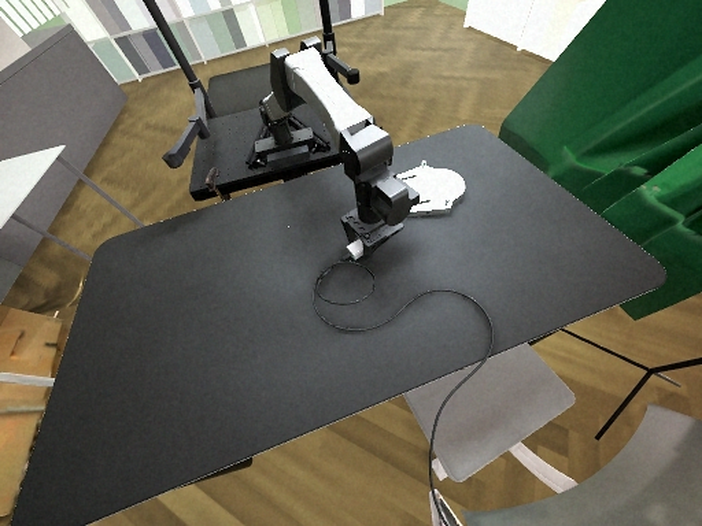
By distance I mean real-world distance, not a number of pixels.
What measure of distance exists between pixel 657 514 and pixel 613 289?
14.53 inches

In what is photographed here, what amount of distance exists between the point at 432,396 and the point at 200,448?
0.569 meters

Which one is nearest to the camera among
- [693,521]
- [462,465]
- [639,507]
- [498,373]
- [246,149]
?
[693,521]

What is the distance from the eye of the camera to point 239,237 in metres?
0.707

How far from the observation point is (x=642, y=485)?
0.443 metres

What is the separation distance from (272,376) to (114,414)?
0.317m

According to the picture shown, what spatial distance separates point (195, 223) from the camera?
75.8cm

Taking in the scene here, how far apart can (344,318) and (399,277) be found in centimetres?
15.9

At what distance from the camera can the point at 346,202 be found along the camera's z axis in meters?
0.736

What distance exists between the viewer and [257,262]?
65.2 centimetres

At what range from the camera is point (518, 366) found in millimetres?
726

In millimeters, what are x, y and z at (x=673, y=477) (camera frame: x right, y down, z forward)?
(555, 369, 428)

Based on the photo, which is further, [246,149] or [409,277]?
[246,149]

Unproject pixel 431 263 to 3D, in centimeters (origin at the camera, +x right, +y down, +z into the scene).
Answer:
(19.1, 0.2, 59.1)

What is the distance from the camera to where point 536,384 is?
0.698 m

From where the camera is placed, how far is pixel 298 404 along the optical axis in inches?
18.16

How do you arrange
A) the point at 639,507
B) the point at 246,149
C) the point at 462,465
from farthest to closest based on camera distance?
the point at 246,149
the point at 462,465
the point at 639,507

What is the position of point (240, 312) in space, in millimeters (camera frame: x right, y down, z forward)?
(-256, 116, 577)

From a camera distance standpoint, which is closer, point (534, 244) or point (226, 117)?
point (534, 244)

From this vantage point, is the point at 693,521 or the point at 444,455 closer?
the point at 693,521

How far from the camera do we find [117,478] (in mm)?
431

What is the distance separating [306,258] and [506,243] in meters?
0.492

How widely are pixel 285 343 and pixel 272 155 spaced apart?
24.61 inches
